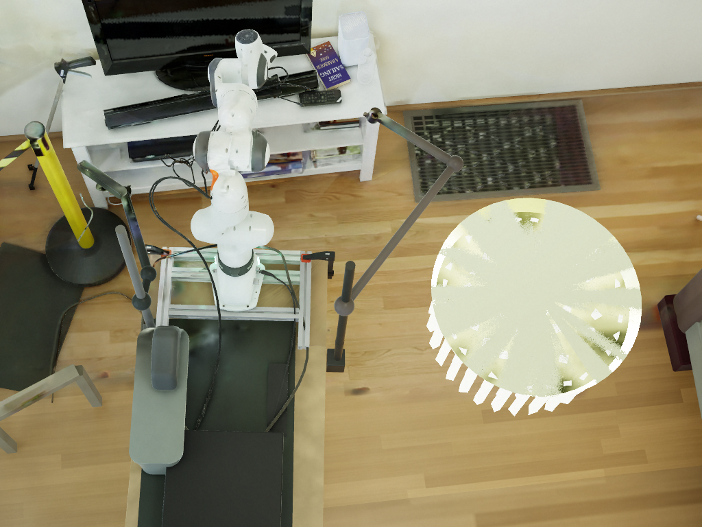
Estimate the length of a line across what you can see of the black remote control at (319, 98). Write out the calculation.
Actual size ≈ 16.2 cm
Edge pixels: (299, 100), (341, 96)
Size in pixels = √((341 - 299)² + (100 - 96)²) = 42 px
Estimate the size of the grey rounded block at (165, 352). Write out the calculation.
Actual size ≈ 20.0 cm
Edge pixels: (163, 390), (167, 326)
Size in pixels = √((167 - 163)² + (390 - 326)²) = 64 px
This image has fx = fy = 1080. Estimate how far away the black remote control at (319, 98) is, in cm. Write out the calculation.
Depth = focal length × actual size / size in pixels = 1080 × 16.2 / 42 = 416.6 cm
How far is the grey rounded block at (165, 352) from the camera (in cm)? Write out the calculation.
Depth = focal length × actual size / size in pixels = 1080 × 20.0 / 64 = 337.5 cm
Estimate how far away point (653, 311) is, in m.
4.528
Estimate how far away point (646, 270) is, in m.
4.598
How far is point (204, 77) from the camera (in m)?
4.109
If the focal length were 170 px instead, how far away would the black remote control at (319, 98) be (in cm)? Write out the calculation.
Depth = focal length × actual size / size in pixels = 170 × 16.2 / 42 = 65.6 cm
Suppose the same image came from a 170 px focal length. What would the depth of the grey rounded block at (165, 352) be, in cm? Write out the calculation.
Depth = focal length × actual size / size in pixels = 170 × 20.0 / 64 = 53.1 cm
